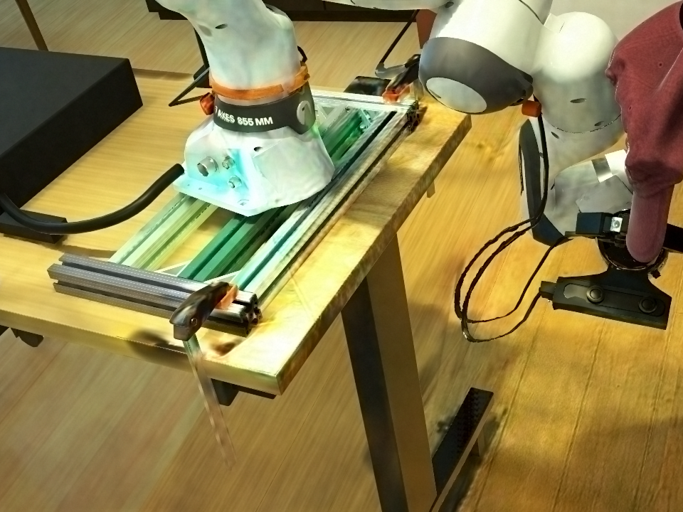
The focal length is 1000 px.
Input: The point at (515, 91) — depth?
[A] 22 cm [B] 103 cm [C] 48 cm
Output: [B]
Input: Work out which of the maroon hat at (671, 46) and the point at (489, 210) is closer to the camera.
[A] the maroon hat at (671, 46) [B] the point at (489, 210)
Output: [A]
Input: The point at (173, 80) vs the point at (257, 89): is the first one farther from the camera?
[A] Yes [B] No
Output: [A]
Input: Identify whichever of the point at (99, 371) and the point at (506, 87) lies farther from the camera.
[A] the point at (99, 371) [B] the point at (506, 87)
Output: [A]
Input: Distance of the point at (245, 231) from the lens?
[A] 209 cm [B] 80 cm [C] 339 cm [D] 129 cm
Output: [D]
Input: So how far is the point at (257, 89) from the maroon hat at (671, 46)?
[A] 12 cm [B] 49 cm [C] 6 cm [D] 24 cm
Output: [B]
